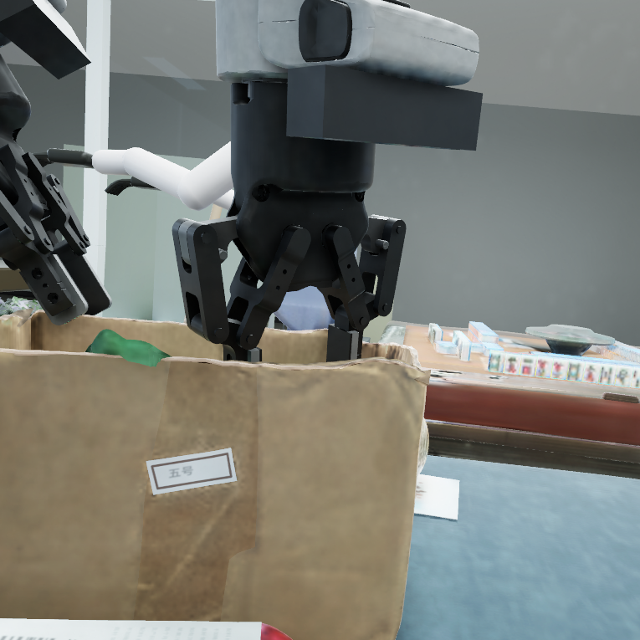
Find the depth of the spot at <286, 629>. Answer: 0.283m
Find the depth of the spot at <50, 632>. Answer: 0.218m
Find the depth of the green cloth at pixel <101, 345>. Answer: 0.258m
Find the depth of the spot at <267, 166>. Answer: 0.281m
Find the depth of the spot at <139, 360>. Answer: 0.260m
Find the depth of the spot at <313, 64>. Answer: 0.244m
